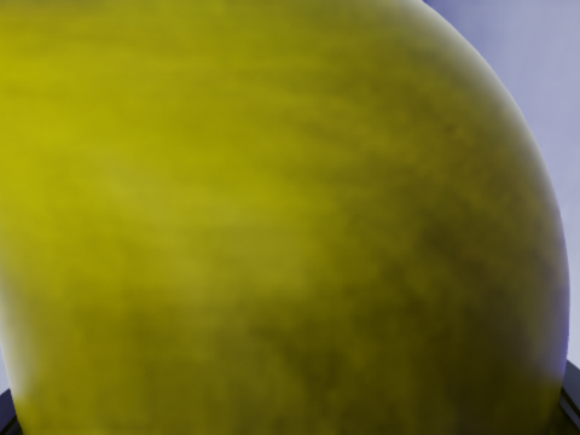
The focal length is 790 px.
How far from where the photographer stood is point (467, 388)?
2.53 inches

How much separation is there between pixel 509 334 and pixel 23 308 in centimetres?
3.9

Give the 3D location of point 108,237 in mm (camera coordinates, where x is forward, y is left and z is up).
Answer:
(54, 12, -1)

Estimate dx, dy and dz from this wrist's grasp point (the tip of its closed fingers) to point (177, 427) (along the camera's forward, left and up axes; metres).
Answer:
(-0.039, 0.010, 0.007)

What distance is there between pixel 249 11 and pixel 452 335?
0.029 metres

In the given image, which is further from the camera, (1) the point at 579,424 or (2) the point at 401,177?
(1) the point at 579,424

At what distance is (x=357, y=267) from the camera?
5.5 centimetres

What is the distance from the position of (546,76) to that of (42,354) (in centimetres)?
13.1

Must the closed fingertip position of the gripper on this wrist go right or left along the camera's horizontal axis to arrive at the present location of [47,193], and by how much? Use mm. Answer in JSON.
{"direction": "left", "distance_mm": 17}

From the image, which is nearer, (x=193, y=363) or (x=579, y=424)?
(x=193, y=363)

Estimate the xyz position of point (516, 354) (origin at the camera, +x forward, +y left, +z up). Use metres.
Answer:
(0.067, -0.019, -0.012)

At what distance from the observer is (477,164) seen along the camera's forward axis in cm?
6.0

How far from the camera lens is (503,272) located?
6.2 centimetres

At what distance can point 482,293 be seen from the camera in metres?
0.061

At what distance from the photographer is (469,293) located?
2.37 inches

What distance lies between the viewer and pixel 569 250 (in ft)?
0.656

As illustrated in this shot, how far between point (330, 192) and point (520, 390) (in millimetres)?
30

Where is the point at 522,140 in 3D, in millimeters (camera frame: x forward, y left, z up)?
(67, -20, 7)

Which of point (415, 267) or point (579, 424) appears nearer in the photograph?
point (415, 267)

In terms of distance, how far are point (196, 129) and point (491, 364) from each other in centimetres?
3.2

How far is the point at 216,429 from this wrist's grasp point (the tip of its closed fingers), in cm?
4.1

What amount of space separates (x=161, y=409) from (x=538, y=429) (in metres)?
0.039

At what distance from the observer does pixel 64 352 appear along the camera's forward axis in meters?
0.062

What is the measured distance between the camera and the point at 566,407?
0.083m
